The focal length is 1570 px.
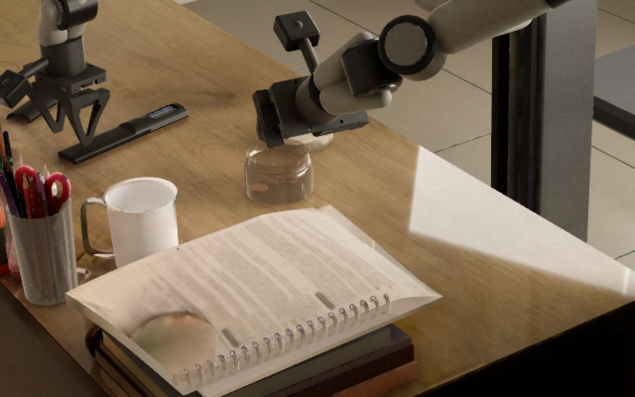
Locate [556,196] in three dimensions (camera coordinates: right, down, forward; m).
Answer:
(0.343, -0.004, 2.261)

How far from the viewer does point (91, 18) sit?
2.008m

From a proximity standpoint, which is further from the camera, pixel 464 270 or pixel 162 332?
pixel 464 270

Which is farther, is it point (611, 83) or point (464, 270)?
point (611, 83)

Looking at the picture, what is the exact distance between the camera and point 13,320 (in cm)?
200.1

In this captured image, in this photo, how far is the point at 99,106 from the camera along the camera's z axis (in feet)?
6.794

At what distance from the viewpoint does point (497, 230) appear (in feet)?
6.232

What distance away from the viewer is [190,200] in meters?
2.002

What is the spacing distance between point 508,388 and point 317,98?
38.0 centimetres

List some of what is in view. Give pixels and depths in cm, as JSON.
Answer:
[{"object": "white mug", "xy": [136, 219], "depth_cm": 178.4}, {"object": "red scissors", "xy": [52, 205], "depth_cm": 174.5}, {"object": "book", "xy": [305, 366], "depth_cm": 154.6}, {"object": "white spiral booklet", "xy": [264, 271], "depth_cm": 165.4}, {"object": "translucent pen cup", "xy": [43, 286], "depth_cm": 177.8}, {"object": "clear coin jar", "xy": [273, 171], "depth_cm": 195.5}]

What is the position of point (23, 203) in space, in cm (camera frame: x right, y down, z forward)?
(-33.1, 0.6, 176.7)

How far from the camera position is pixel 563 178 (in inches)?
88.76

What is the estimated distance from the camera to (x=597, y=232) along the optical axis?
338.5cm

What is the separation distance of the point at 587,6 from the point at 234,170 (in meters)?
0.536

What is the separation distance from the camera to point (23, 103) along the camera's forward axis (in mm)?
2290

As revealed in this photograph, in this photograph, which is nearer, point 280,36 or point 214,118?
point 280,36

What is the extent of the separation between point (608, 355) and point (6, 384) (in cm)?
83.1

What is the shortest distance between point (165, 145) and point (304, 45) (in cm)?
41.9
